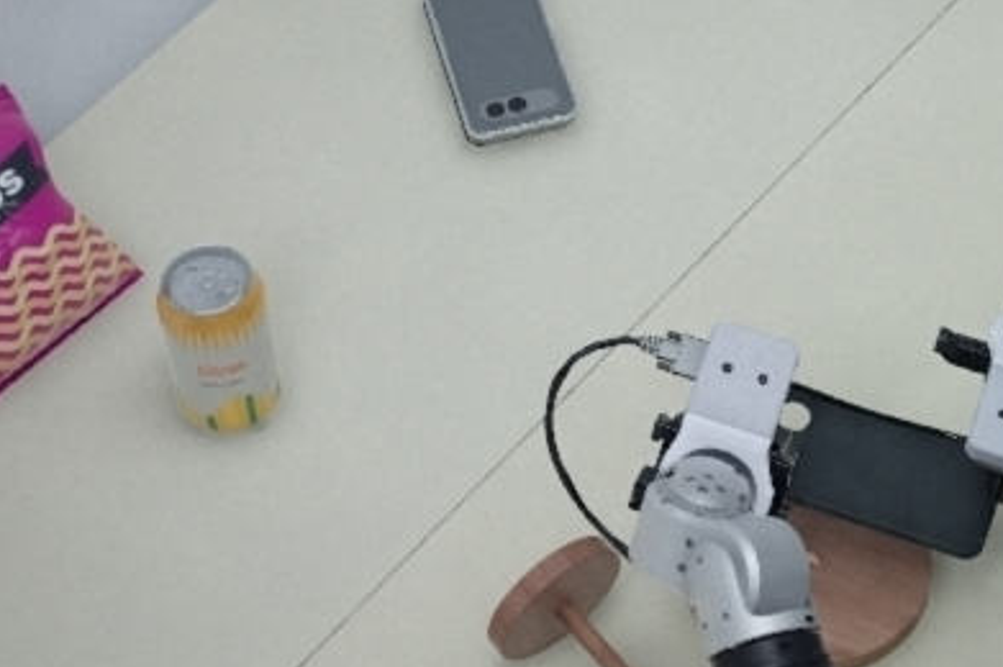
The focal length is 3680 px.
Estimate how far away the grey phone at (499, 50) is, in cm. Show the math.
Real size ~ 7.5 cm
Edges: (446, 68), (553, 32)
Apparent size = sqrt((553 - 446)**2 + (68 - 32)**2) = 113 px
Distance = focal length * real size / apparent size = 3680 * 7.5 / 113 = 244.2 cm
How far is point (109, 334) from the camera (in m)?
2.297
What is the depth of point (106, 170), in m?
2.385
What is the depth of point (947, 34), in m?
2.446
